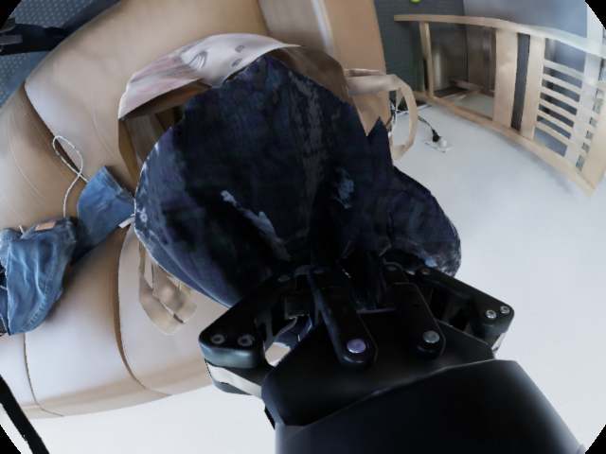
Query: Which one's further back, the point at (53, 135) or the wooden chair at (529, 95)? Answer in a sentence.
Result: It's the wooden chair at (529, 95).
Query: Is the blue denim clothing at (37, 288) further back in the scene than the point at (226, 90)? Answer yes or no.
Result: Yes.
Query: What is the depth value of the point at (110, 222)? Answer in a sentence.
Result: I'd say 55.1 cm.
Query: For this image, determine the depth of the point at (217, 422). Answer in a sentence.
Result: It's about 39.3 cm away.
Query: Relative to the camera, is the point at (264, 303) farther off than the point at (126, 10)? Answer yes or no.
Result: No.
Query: Estimate depth: the point at (302, 207). Tell me briefly.
Result: 14.3 cm, roughly.
Query: Estimate the true distance between the wooden chair at (529, 95) and the blue denim clothing at (37, 288). Tell me briefly.
Result: Roughly 160.2 cm.
